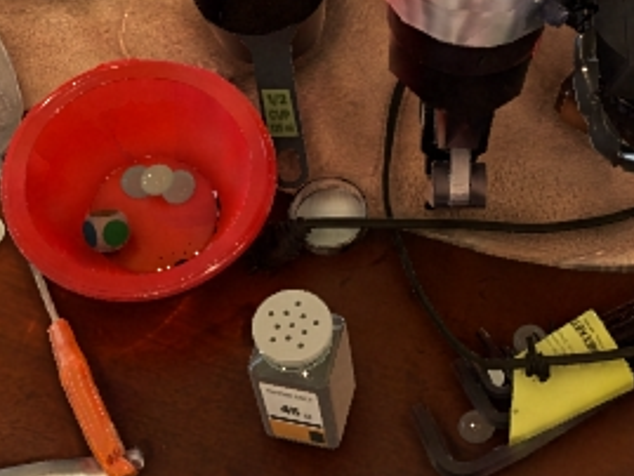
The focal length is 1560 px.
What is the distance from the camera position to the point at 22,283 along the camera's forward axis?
0.888 meters

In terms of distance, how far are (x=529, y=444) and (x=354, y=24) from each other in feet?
0.936

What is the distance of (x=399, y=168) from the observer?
0.898 m

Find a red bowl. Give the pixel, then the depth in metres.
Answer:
(62, 154), 0.892 metres

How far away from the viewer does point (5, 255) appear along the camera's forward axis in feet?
2.946

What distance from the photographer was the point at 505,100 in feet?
2.472

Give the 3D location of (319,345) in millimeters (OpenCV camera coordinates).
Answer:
(1, 51, 742)

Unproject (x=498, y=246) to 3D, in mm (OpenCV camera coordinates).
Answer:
(102, 4, 868)

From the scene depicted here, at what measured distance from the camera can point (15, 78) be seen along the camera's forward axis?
0.926m

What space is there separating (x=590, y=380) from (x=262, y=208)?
0.649 feet

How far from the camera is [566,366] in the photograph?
81.4cm

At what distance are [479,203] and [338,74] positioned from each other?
0.193m

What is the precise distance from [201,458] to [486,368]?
15.9cm

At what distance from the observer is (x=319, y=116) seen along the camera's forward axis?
3.011 feet

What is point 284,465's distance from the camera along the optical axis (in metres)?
0.824
